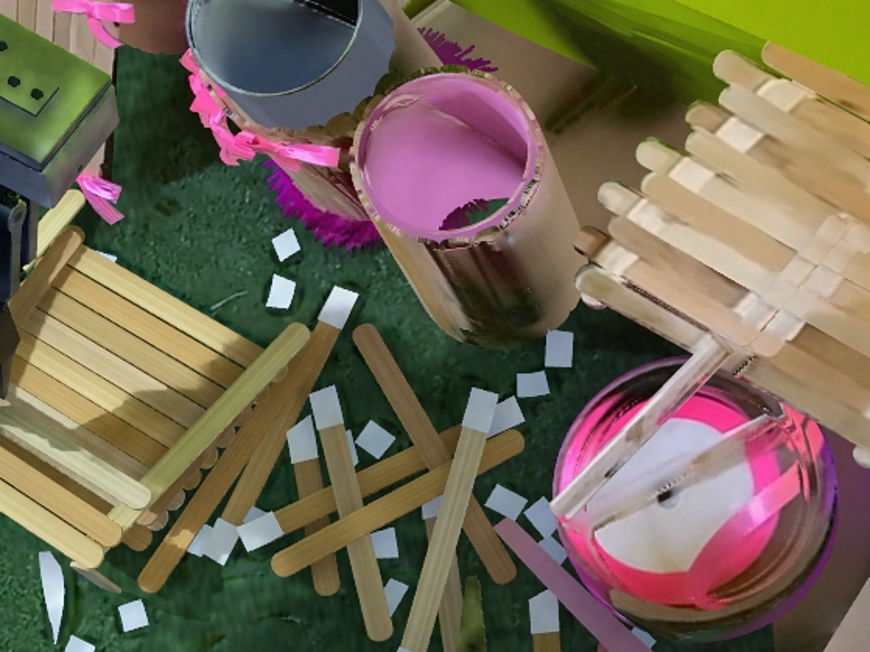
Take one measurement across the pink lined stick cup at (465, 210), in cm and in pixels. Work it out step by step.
Actual span ≈ 6.5 cm
Opposite edges: (393, 255), (552, 159)
Span in the image = √((552 - 393)² + (255 - 159)²) = 186 px
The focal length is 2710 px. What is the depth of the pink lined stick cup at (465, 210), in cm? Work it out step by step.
Depth = focal length × actual span / span in the image = 2710 × 6.5 / 186 = 94.7 cm
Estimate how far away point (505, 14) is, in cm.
104.5
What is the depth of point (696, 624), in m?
0.949
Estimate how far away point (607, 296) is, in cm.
93.9
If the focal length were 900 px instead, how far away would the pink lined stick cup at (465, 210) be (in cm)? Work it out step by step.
Depth = focal length × actual span / span in the image = 900 × 6.5 / 186 = 31.5 cm
